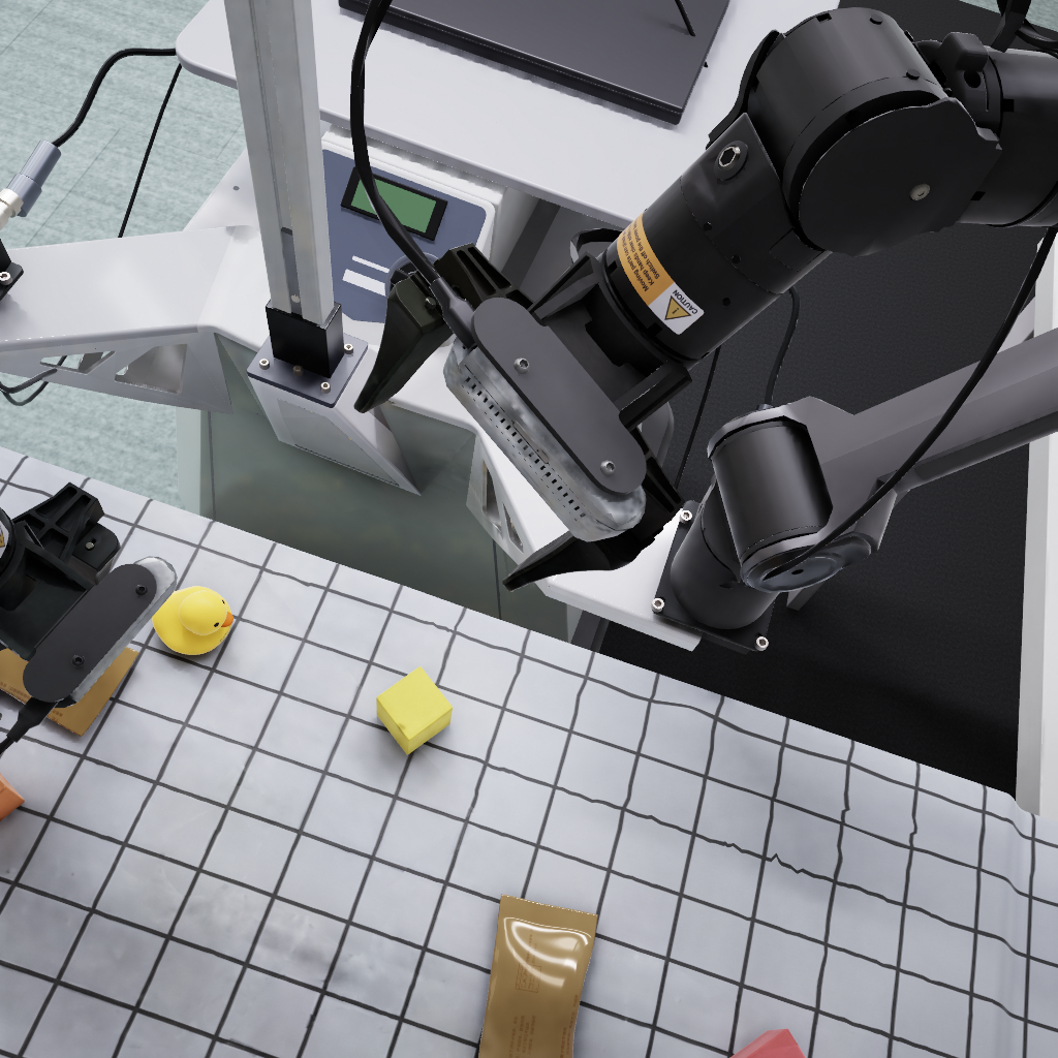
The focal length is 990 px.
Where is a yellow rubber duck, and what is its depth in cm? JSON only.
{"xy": [176, 624], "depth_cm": 64.1}
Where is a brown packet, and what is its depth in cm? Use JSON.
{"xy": [524, 1004], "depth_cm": 56.5}
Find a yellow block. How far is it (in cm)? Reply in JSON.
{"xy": [425, 711], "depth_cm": 62.1}
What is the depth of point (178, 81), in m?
2.003
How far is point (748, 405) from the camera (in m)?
1.799
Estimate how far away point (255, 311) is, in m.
0.830
